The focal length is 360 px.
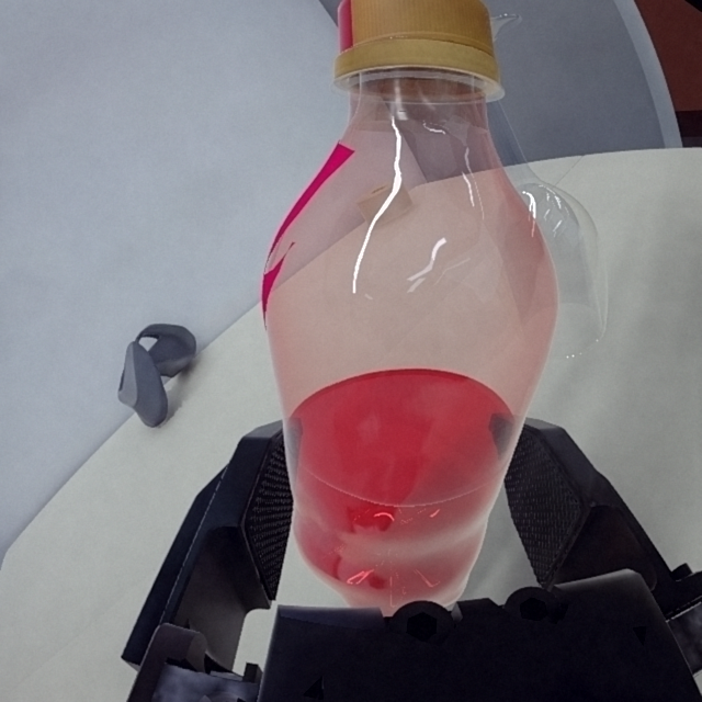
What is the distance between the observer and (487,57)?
42mm

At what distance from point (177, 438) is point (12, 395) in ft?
1.286

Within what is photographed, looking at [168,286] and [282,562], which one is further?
[168,286]

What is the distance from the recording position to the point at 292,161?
0.620 m

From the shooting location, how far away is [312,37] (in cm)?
56.8

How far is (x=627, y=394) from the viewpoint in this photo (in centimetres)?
14.2

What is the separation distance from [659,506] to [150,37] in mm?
865

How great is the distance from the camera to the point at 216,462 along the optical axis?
29.0 cm

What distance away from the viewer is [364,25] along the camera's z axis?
42mm

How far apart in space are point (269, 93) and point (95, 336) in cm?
54.5

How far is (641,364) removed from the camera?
14.8cm

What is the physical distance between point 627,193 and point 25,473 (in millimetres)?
990

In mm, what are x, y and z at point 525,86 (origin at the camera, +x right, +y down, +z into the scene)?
(310, -469, 468)

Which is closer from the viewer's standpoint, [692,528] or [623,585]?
[623,585]

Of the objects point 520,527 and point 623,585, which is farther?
point 520,527

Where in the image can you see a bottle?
[383,323]

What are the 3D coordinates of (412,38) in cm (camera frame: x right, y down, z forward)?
(0.9, -4.8, 4.0)

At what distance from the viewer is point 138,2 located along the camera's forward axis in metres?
0.371
